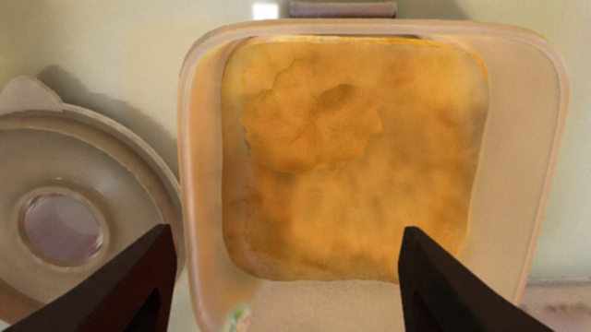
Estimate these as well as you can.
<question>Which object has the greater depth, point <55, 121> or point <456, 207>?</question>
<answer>point <55, 121></answer>
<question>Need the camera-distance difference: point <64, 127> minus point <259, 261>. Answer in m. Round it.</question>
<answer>0.03</answer>
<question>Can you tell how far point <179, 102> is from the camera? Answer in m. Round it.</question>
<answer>0.12</answer>
